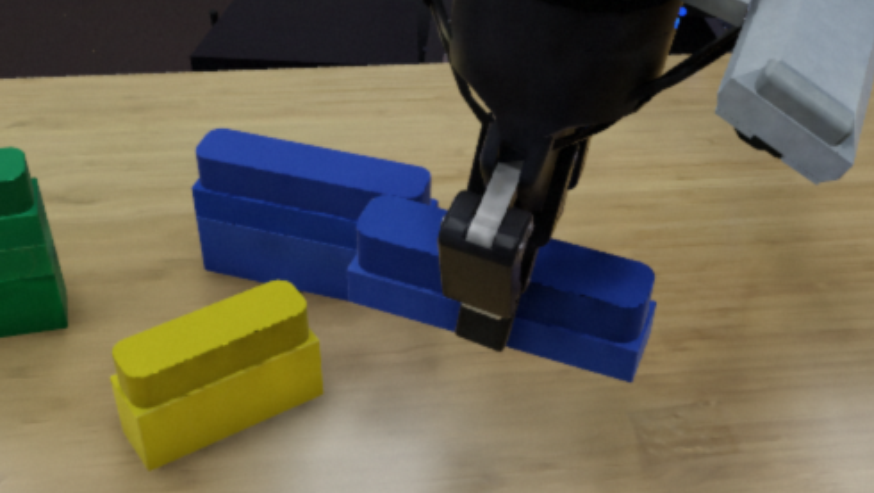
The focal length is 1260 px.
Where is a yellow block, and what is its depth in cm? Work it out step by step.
Position in the image: (216, 350)
Opposite edges: (118, 412), (314, 334)
Size in the image = √((314 − 118)² + (412 − 334)²) = 211 px
True size ≈ 9.8 cm
Distance from the camera = focal length × true size / size in the image = 1260 × 9.8 / 211 = 58.5 cm
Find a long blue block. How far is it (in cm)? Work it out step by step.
Position in the image: (577, 306)
Opposite edges: (570, 365), (602, 252)
Size in the image = √((602 − 570)² + (365 − 252)²) = 117 px
True size ≈ 4.9 cm
Distance from the camera = focal length × true size / size in the image = 1260 × 4.9 / 117 = 52.8 cm
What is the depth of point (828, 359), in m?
0.667
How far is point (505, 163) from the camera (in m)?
0.428
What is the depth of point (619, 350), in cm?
50.4
